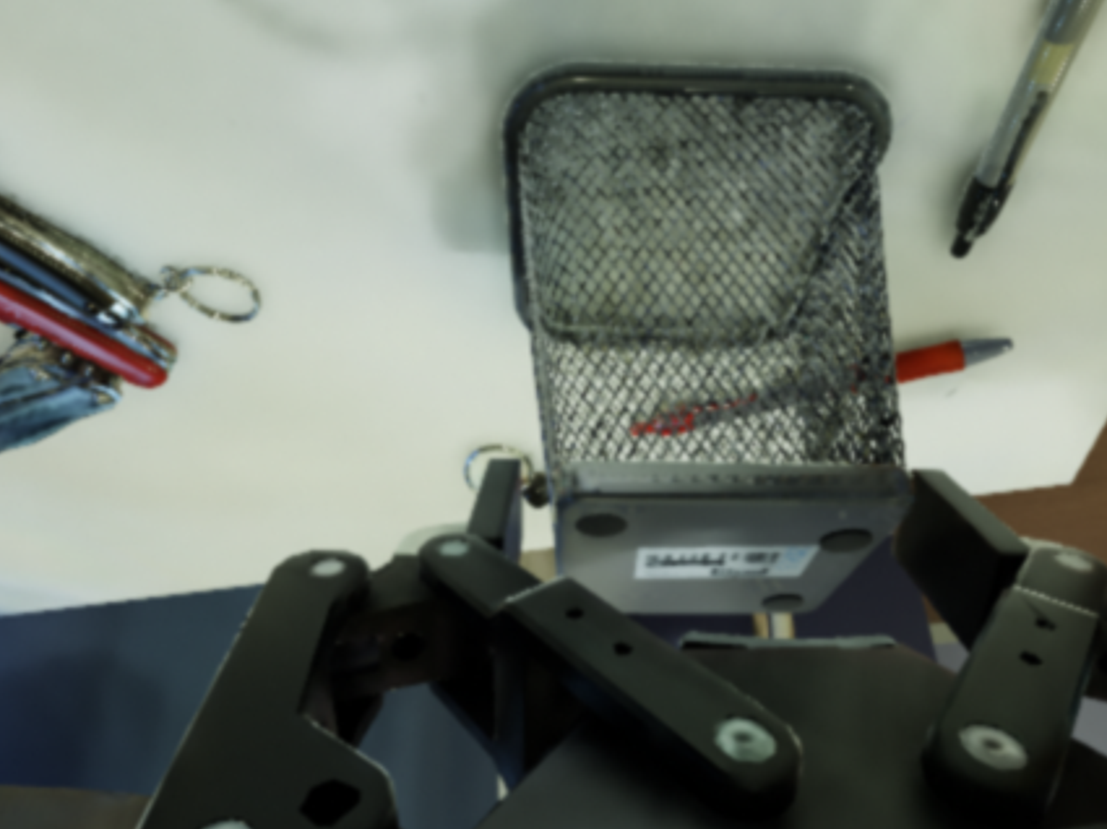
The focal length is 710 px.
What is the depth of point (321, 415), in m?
0.30
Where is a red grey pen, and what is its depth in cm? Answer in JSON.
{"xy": [905, 366], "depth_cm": 25.5}
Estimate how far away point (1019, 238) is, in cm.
21.4
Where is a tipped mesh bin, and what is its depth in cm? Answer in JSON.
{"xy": [681, 546], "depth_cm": 14.6}
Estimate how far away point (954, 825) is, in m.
0.07
